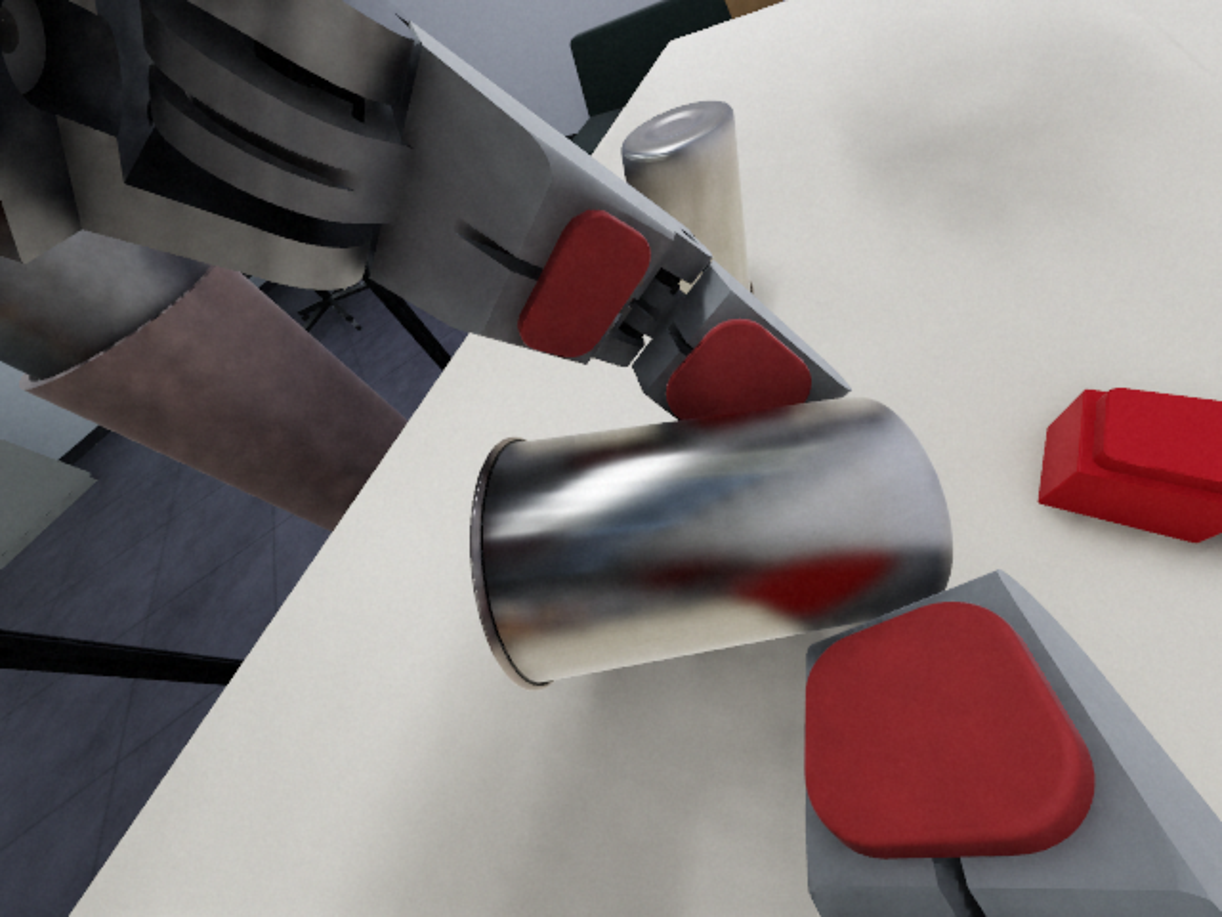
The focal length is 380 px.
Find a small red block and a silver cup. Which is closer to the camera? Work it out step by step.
Small red block: pixel (1112, 451), depth ≈ 10.0 cm
Silver cup: pixel (615, 585), depth ≈ 6.8 cm
Depths: 6.8 < 10.0
Answer: silver cup
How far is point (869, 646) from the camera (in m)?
0.062
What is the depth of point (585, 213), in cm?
6.8
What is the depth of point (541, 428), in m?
0.203
